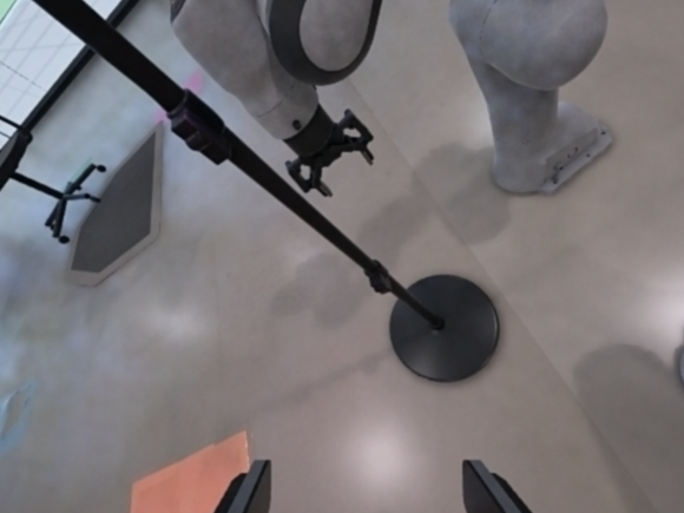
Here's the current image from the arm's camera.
Under 0.3 metres from the camera, the black phone stand near (434, 309)? Answer yes or no.
Answer: no
Under 0.2 metres from the camera, pixel (514, 114)? Answer yes or no.
Answer: no
Under 0.44 metres from the camera, pixel (342, 6)? Answer yes or no.
Answer: yes
Under 0.5 metres from the camera, pixel (202, 302)? Answer yes or no.
Answer: no
Under 0.7 metres from the camera, pixel (485, 32)? Answer yes or no.
Answer: yes
